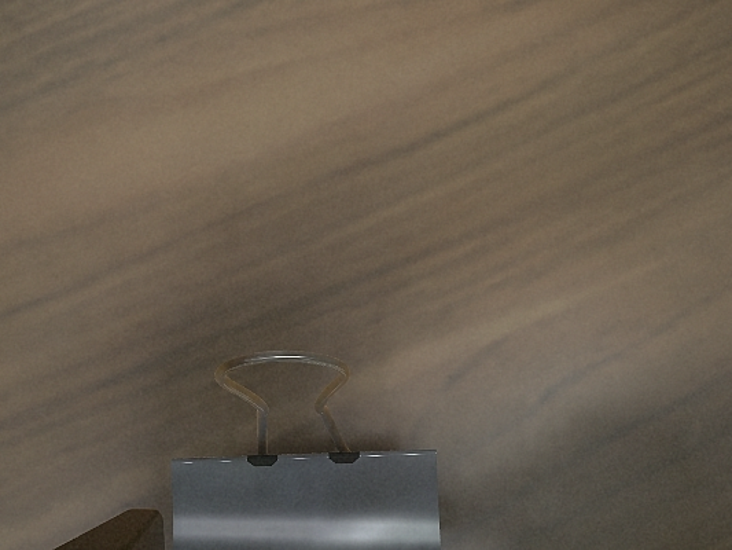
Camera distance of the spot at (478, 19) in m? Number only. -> 0.208
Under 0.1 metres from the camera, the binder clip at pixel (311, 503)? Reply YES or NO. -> NO
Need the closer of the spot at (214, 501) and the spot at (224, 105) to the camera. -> spot at (214, 501)
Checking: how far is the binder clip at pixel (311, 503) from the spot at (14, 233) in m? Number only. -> 0.100
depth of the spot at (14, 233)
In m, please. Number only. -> 0.199
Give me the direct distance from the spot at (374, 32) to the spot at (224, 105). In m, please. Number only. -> 0.041
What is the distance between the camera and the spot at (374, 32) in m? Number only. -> 0.207
